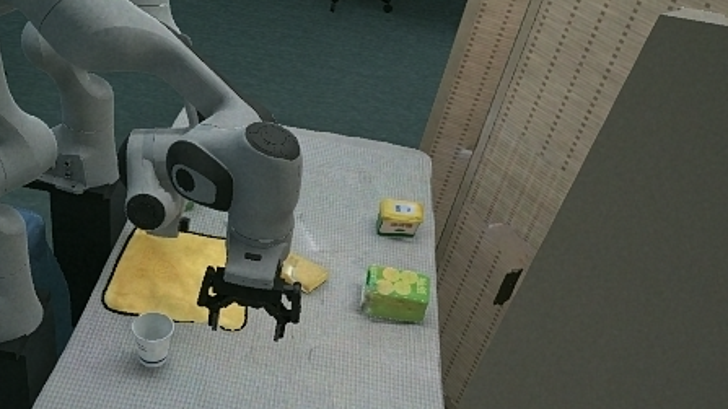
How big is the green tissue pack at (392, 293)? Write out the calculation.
True size ≈ 13.7 cm
Edge pixels: (361, 288), (428, 299)
Size in pixels = √((428 − 361)² + (299 − 288)²) = 68 px
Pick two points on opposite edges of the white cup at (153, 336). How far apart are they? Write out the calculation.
True size ≈ 9.9 cm
Edge pixels: (153, 311), (153, 366)
Size in pixels = 366 − 311 = 55 px
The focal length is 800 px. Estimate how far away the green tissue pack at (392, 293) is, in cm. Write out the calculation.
Depth = focal length × true size ÷ size in pixels = 800 × 13.7 ÷ 68 = 161.2 cm
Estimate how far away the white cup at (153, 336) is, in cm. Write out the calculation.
Depth = focal length × true size ÷ size in pixels = 800 × 9.9 ÷ 55 = 144.0 cm
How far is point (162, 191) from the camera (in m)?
1.41
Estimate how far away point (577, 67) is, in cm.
178.5
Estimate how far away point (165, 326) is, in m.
1.46
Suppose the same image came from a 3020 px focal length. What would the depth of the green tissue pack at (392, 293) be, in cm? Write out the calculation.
Depth = focal length × true size ÷ size in pixels = 3020 × 13.7 ÷ 68 = 608.4 cm
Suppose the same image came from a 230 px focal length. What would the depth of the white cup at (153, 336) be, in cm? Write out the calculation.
Depth = focal length × true size ÷ size in pixels = 230 × 9.9 ÷ 55 = 41.4 cm
